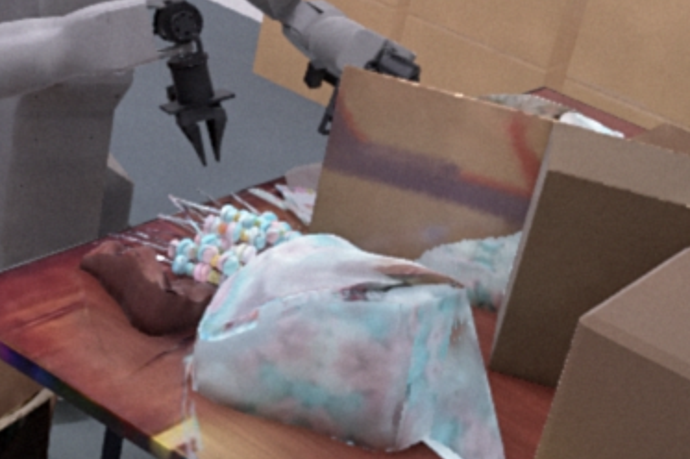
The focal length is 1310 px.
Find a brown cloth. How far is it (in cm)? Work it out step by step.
Position in the image: (156, 315)
Edges: (125, 316), (159, 260)
Size in pixels = sqrt((159 - 125)^2 + (316 - 260)^2) = 66 px
True size: about 8.4 cm
Depth = focal length * true size / size in pixels = 1310 * 8.4 / 66 = 166.7 cm
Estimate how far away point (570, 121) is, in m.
2.21
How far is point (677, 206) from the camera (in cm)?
160.2
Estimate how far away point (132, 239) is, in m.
1.84
